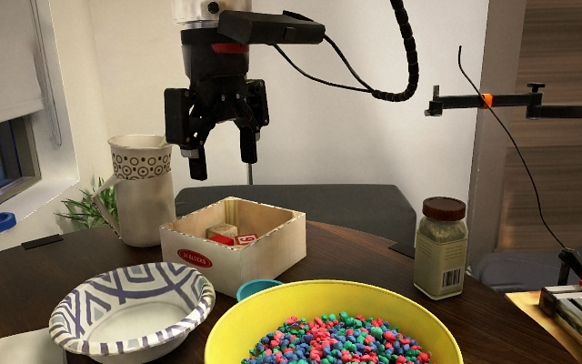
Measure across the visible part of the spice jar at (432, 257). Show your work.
Real size ≈ 5.4 cm
Opposite edges: (414, 256), (465, 261)
Size in the image = √((465 − 414)² + (261 − 256)²) = 51 px
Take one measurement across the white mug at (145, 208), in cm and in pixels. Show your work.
Real size ≈ 10.1 cm
Opposite edges: (100, 213), (174, 205)
Size in the image = √((174 − 100)² + (213 − 205)²) = 74 px
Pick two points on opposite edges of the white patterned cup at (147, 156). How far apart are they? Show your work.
Real size ≈ 7.6 cm
Opposite edges: (112, 156), (170, 156)
Size in the image = 170 − 112 = 58 px
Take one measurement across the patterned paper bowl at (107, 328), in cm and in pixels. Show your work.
Real size ≈ 14.5 cm
Opposite edges: (49, 328), (214, 302)
Size in the image = √((214 − 49)² + (328 − 302)²) = 167 px
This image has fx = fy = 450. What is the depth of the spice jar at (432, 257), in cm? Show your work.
Distance = focal length × real size ÷ size in the image = 450 × 5.4 ÷ 51 = 47.6 cm
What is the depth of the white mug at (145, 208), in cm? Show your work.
Distance = focal length × real size ÷ size in the image = 450 × 10.1 ÷ 74 = 61.4 cm
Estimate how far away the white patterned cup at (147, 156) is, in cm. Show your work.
Distance = focal length × real size ÷ size in the image = 450 × 7.6 ÷ 58 = 59.0 cm
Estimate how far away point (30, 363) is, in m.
0.407
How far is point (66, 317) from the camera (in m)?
0.426
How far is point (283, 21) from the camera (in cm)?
45.5
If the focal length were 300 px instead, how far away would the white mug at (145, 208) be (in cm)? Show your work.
Distance = focal length × real size ÷ size in the image = 300 × 10.1 ÷ 74 = 40.9 cm
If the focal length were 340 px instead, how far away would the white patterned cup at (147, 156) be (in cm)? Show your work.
Distance = focal length × real size ÷ size in the image = 340 × 7.6 ÷ 58 = 44.6 cm
